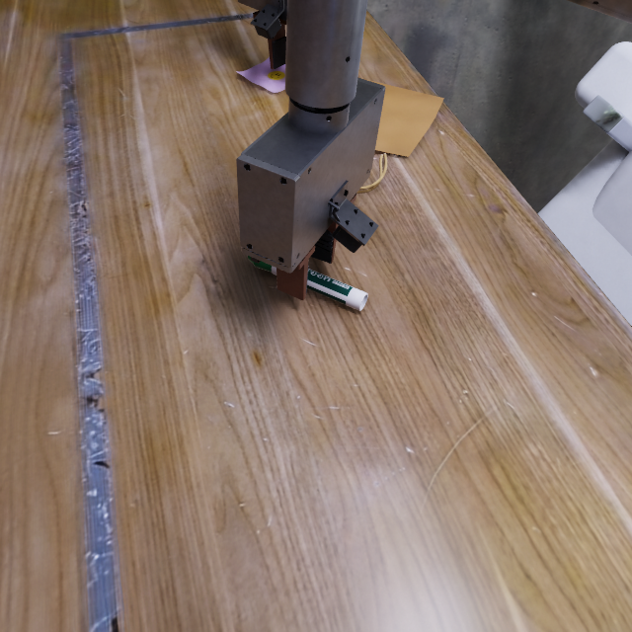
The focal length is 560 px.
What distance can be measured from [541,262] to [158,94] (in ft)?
1.763

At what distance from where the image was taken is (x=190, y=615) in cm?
34.6

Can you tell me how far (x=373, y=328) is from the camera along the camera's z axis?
0.494m

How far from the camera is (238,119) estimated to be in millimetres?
710

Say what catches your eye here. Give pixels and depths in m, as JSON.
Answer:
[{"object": "brown paper bag", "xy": [395, 132], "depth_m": 0.687}]

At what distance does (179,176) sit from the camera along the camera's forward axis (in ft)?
2.076

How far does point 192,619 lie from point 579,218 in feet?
2.515

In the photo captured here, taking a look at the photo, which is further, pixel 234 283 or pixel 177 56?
pixel 177 56

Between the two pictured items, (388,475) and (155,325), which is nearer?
(388,475)

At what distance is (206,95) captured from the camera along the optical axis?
748mm

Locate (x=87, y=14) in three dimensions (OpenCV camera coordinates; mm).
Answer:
(-373, -492, 907)

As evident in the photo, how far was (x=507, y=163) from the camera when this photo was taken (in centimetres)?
158.1

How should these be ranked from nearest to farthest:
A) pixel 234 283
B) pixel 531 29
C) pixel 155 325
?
pixel 155 325
pixel 234 283
pixel 531 29

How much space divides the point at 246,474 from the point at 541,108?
1408 millimetres

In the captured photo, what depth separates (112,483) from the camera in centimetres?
40.0

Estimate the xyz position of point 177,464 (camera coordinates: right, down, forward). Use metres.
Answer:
(-0.102, 0.109, 0.409)

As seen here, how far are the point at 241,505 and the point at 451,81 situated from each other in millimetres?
1244

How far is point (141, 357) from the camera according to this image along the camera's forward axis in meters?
0.470
